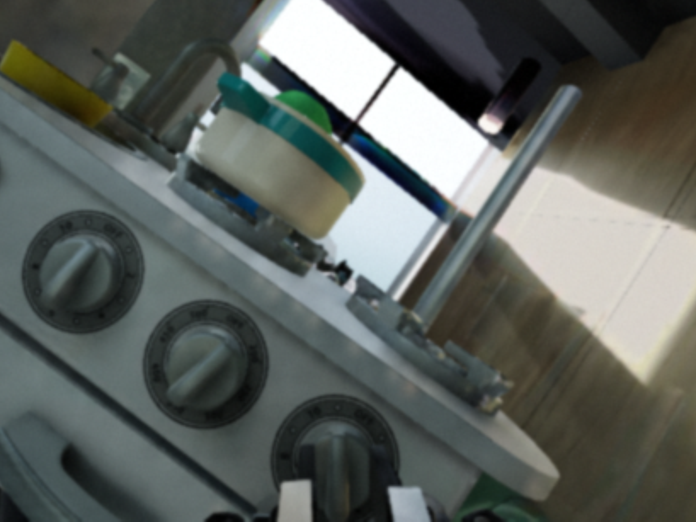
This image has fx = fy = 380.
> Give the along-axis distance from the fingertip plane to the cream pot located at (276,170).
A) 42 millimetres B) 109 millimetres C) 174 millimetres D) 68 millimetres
D)
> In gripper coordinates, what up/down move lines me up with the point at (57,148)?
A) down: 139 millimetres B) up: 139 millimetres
B)
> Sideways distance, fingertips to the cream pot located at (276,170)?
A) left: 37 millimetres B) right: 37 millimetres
A)
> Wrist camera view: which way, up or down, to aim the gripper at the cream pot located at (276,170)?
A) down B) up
B)
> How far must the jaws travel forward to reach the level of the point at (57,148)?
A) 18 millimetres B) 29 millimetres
A)
